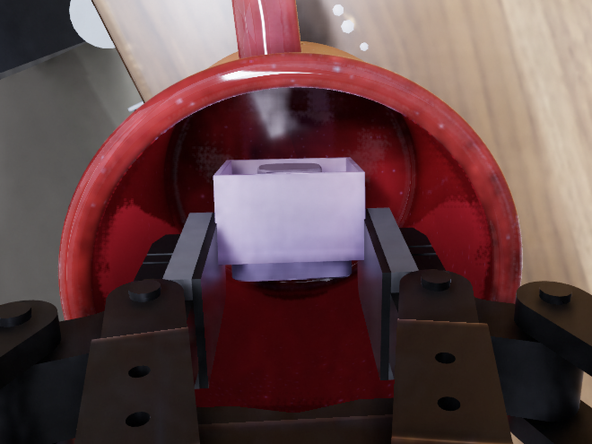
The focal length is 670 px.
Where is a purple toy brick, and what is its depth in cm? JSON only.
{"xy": [261, 212], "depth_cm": 14.0}
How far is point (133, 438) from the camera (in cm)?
6.7
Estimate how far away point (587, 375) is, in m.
0.24
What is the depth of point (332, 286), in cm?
21.4
